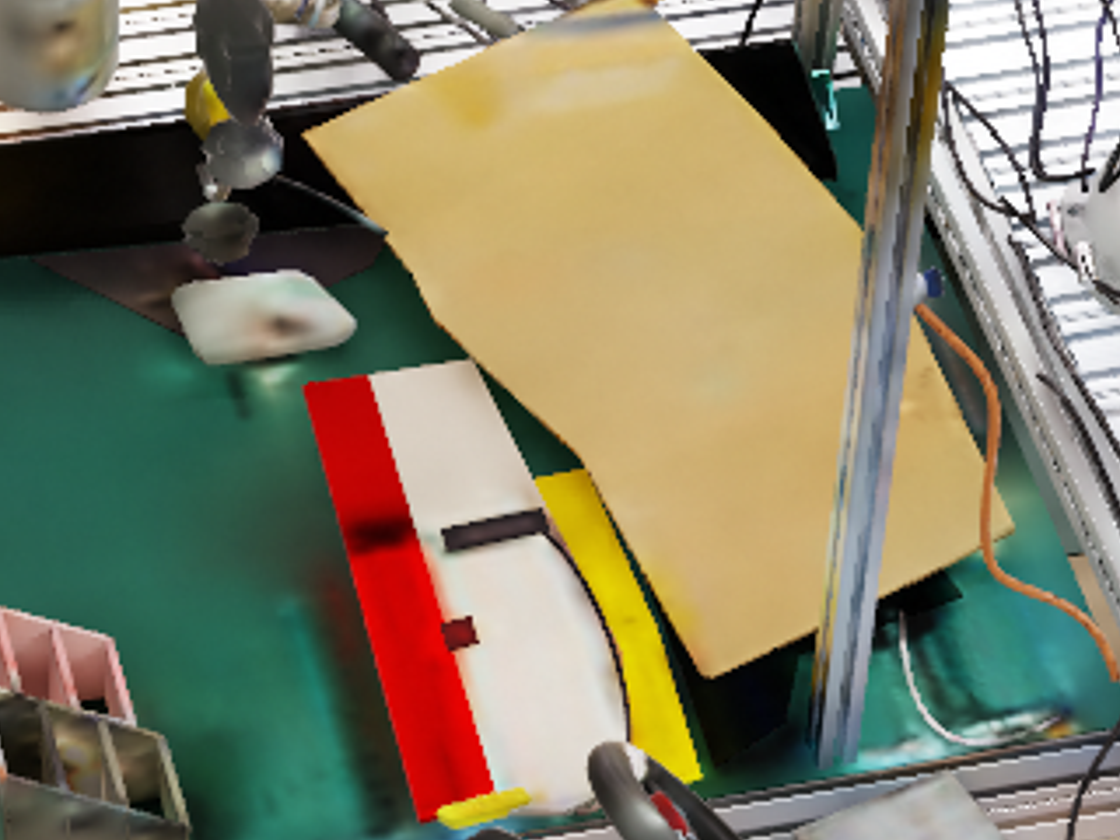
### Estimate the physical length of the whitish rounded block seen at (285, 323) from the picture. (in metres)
0.12

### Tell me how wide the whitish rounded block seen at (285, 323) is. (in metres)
0.06

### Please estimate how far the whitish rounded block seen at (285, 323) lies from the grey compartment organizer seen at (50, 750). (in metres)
0.51

